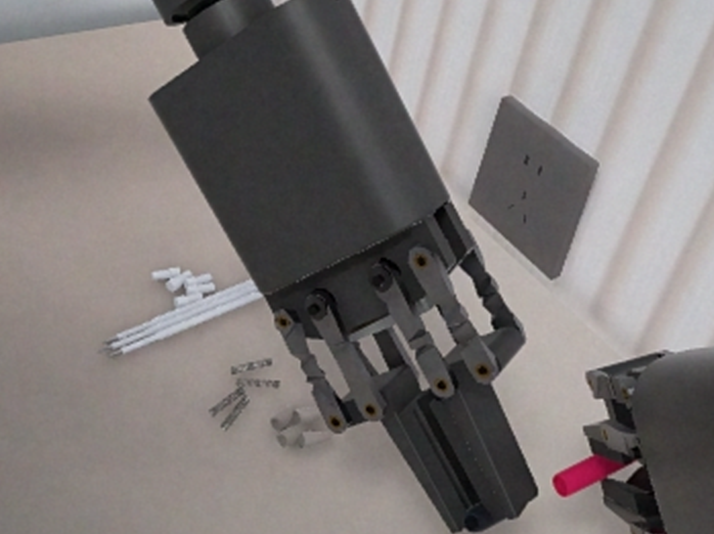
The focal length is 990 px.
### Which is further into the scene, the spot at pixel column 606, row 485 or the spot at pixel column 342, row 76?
the spot at pixel column 606, row 485

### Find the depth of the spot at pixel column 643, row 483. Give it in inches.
16.6 in

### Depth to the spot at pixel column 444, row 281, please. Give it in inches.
14.2 in

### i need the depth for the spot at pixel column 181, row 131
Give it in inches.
15.5 in

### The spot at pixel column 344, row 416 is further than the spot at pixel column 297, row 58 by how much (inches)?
2.3 in

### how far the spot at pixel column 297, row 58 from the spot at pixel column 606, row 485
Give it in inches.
9.0 in

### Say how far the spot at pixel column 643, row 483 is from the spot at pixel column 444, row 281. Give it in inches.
5.4 in

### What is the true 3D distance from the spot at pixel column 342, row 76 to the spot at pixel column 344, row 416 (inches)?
5.6 in

